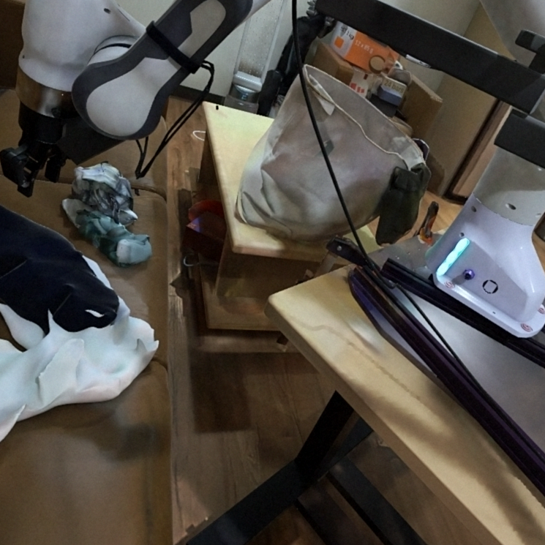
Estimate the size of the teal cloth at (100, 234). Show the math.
True span ~ 18.4 cm
Edges: (75, 221), (147, 259)
Span in pixels = sqrt((147 - 75)**2 + (259 - 221)**2) = 81 px
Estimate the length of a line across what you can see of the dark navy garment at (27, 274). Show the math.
True span ~ 16.9 cm
Edges: (7, 305), (57, 232)
Span in pixels = sqrt((57 - 7)**2 + (305 - 232)**2) = 88 px
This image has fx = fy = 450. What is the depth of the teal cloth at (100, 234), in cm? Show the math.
Depth = focal length * true span / span in pixels = 450 * 18.4 / 81 = 102.2 cm
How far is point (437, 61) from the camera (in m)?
0.285
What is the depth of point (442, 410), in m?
0.561
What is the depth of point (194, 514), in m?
1.035
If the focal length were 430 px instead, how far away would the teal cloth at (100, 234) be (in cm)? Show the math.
Depth = focal length * true span / span in pixels = 430 * 18.4 / 81 = 97.7 cm
